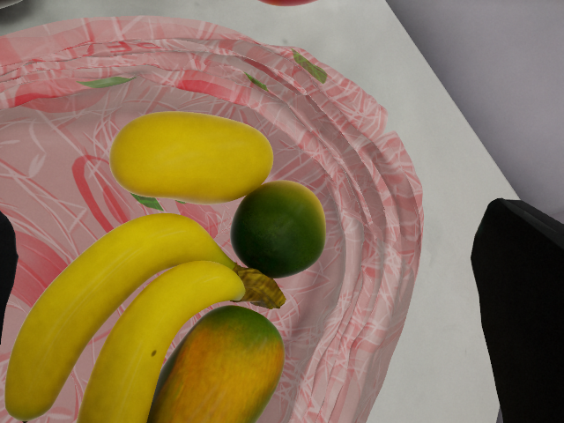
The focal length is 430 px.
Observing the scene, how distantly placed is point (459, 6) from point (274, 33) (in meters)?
0.363

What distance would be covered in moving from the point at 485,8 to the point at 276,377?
63.7 centimetres

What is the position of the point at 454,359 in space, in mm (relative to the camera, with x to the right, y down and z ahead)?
(199, 171, 500)

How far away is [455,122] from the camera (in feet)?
2.180

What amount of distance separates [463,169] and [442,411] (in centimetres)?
34.2

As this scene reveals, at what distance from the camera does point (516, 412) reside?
66 mm

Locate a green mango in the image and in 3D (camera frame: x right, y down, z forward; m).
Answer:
(289, 226), at (0.005, 0.010, 0.311)

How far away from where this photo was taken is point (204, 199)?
0.310 meters

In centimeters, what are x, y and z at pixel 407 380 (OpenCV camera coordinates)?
(12.9, 17.3, 44.4)

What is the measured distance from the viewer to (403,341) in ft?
1.497

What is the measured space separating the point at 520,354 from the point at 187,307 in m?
0.219

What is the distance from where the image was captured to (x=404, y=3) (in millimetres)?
703

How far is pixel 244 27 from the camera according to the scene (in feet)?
1.464

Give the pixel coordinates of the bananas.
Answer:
[207,279]

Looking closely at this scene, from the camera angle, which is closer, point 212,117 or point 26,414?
point 26,414

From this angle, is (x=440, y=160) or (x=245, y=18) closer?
(x=245, y=18)

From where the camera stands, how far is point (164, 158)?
0.276m

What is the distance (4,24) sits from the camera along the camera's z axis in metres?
0.303

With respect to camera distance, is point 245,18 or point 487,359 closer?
point 245,18

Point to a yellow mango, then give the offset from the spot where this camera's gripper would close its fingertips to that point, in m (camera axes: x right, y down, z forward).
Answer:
(198, 151), offset (-0.049, -0.050, 0.202)
